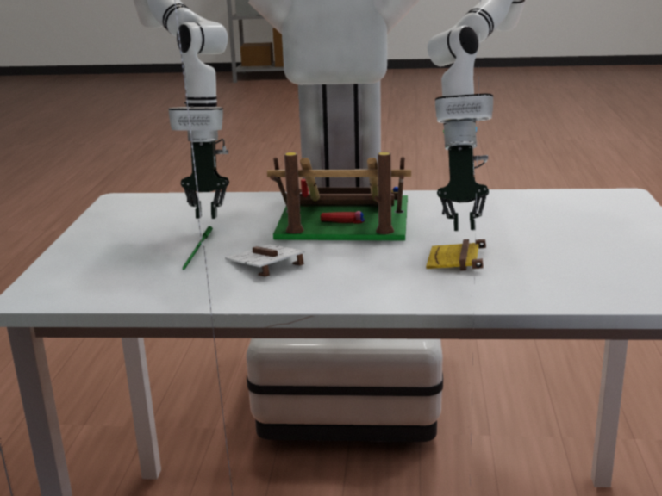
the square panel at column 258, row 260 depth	144 cm
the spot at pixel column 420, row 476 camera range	207 cm
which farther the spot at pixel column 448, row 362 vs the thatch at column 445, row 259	the spot at pixel column 448, row 362
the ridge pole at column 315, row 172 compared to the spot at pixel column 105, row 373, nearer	the ridge pole at column 315, row 172
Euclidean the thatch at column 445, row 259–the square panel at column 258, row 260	32 cm
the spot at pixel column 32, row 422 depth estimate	144 cm
